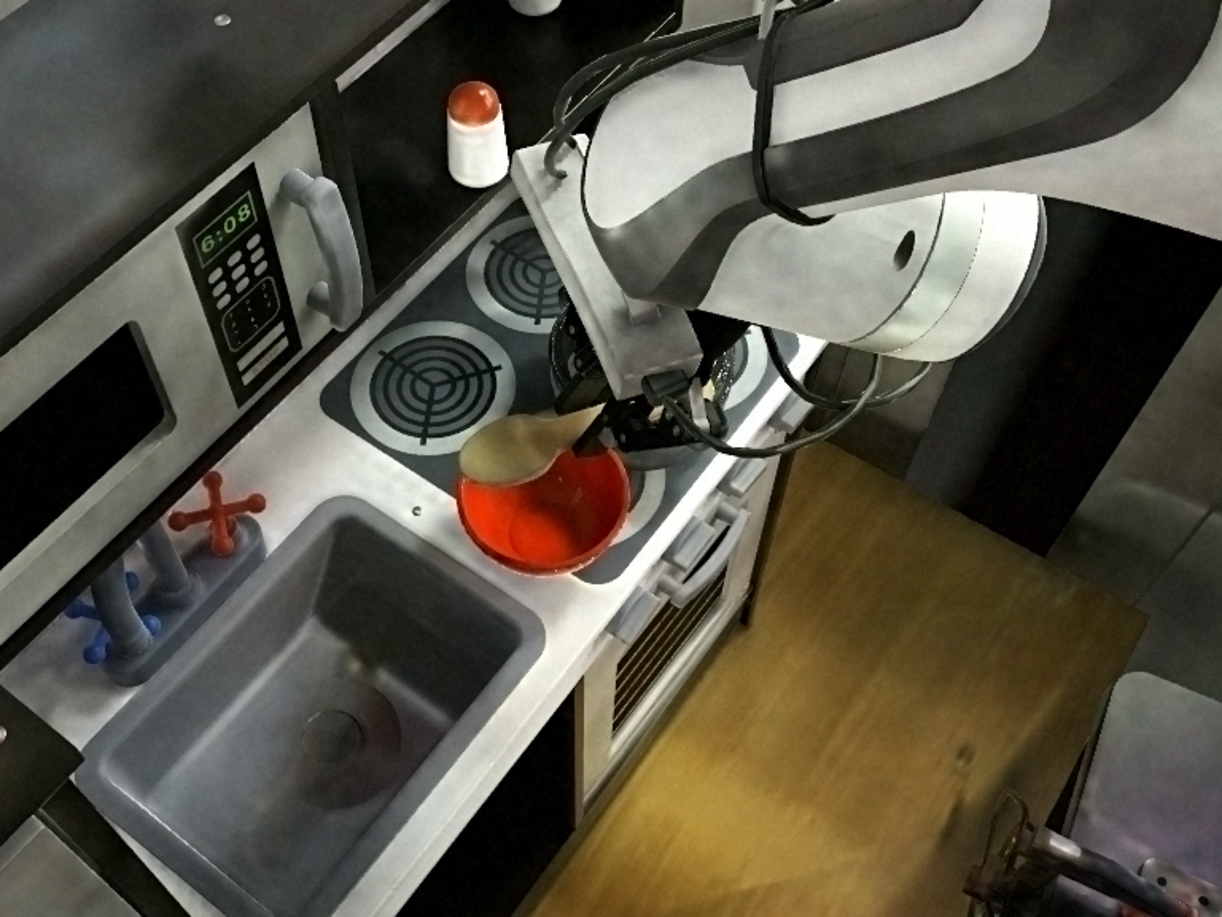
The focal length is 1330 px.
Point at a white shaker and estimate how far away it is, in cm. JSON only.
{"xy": [476, 129], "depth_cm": 72.9}
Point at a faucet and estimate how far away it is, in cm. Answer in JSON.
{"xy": [128, 626], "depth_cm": 70.3}
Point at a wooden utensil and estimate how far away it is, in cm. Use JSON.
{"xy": [514, 446], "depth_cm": 77.7}
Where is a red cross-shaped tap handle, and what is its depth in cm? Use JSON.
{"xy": [221, 543], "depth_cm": 80.9}
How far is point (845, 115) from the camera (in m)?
0.39
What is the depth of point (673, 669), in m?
1.24
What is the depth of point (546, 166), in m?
0.57
